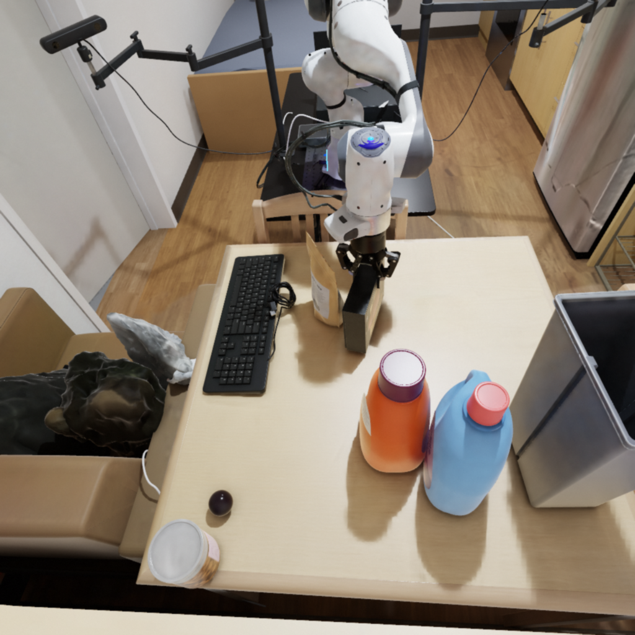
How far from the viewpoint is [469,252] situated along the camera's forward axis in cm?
117.3

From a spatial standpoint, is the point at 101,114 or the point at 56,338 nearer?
the point at 56,338

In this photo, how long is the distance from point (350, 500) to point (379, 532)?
7.5cm

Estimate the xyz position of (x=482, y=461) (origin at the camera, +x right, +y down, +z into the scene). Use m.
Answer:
(0.240, 0.209, 0.595)

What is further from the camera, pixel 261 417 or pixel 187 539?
pixel 261 417

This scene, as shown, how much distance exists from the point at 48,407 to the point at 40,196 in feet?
4.040

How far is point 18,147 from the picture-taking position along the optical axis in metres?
1.722

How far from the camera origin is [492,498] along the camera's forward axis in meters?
0.768

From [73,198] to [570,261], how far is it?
256.4 cm

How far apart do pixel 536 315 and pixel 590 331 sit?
382 mm

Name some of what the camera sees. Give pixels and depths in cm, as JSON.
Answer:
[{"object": "black keyboard", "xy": [227, 376], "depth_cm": 95.9}, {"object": "clear jar", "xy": [182, 553], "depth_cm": 65.1}, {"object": "blue detergent bottle", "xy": [456, 488], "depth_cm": 64.2}, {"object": "orange detergent bottle", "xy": [394, 443], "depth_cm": 68.6}, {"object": "black box", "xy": [354, 325], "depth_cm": 90.8}, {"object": "black jacket", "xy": [133, 402], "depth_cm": 92.6}]

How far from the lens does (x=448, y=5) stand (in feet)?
4.421

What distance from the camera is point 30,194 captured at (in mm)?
1811

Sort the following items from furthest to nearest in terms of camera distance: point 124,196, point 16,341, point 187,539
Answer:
point 124,196 → point 16,341 → point 187,539

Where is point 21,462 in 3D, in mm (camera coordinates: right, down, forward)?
(-591, 289, 818)

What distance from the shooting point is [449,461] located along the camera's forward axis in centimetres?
62.4

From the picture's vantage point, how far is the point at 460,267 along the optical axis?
1.139 metres

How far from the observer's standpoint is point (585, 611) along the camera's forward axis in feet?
2.179
